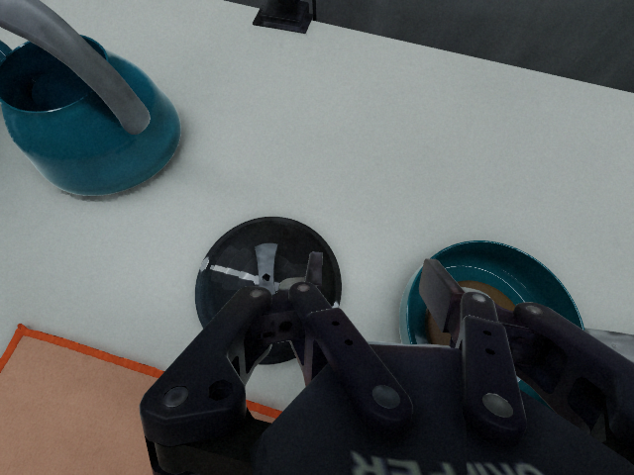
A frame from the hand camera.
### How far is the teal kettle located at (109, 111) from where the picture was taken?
20.8 cm

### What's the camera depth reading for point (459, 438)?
6.4 cm

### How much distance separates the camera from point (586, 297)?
21.9 cm

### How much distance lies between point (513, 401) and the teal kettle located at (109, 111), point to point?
27.3 cm

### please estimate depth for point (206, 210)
24.6 cm

